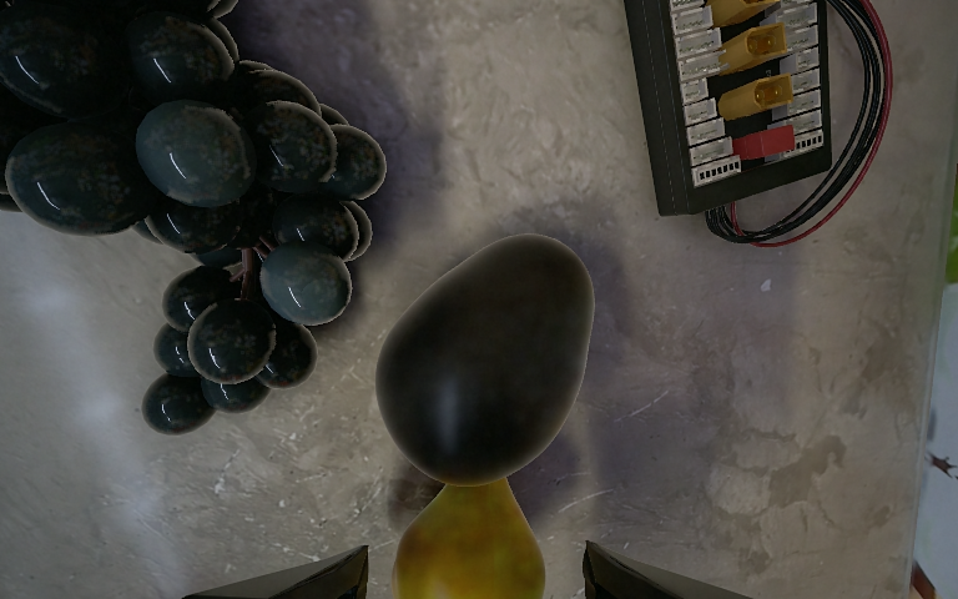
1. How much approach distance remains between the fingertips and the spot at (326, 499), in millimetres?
9 mm
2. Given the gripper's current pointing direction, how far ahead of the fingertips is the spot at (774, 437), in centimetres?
5.0 cm
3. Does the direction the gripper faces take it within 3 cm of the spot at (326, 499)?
No
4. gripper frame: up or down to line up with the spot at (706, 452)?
Up
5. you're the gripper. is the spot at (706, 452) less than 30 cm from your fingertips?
Yes
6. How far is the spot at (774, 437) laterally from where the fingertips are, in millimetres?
144 mm to the right
